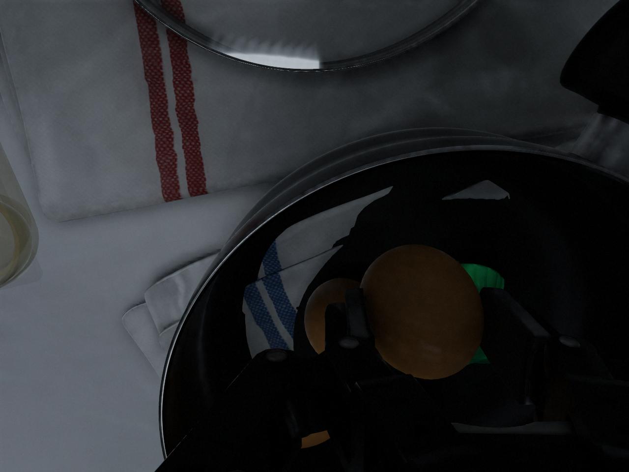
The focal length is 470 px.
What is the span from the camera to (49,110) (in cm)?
24.7

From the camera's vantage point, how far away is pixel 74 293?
294 mm

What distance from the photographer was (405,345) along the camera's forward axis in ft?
0.465

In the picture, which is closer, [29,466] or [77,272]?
[77,272]

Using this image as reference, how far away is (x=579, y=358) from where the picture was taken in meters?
0.113

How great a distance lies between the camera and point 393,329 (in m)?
0.145

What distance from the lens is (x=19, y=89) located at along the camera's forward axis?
242 mm

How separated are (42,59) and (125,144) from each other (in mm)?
56

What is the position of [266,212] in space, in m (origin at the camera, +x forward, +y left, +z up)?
(0.174, 0.018, 0.009)

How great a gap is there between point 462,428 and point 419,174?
18.6 centimetres

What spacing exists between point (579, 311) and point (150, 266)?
0.259 meters

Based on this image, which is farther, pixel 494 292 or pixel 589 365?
pixel 494 292

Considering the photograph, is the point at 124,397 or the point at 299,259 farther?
the point at 124,397

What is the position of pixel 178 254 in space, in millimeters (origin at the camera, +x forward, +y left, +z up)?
(285, 82, -11)

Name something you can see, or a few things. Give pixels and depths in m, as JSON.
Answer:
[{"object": "egg", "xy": [429, 303], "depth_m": 0.142}]

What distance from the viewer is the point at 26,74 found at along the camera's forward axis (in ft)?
0.787

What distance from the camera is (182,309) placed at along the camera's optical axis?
0.285 m

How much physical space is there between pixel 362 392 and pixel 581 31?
0.229 m
